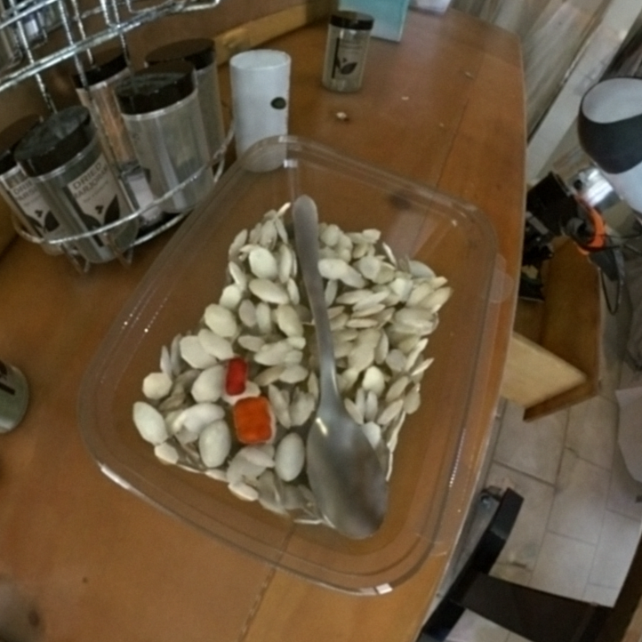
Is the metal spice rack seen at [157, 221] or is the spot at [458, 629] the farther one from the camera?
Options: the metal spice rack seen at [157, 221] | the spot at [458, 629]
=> the spot at [458, 629]
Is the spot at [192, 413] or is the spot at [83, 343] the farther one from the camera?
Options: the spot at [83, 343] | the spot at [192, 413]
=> the spot at [83, 343]
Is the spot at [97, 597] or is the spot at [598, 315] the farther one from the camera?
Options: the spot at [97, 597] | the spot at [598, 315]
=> the spot at [598, 315]
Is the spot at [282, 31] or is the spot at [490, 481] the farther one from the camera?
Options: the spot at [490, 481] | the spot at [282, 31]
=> the spot at [490, 481]
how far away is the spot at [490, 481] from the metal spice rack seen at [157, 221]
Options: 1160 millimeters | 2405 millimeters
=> 1160 millimeters
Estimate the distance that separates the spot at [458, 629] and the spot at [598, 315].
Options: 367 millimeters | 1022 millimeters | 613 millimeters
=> 1022 millimeters
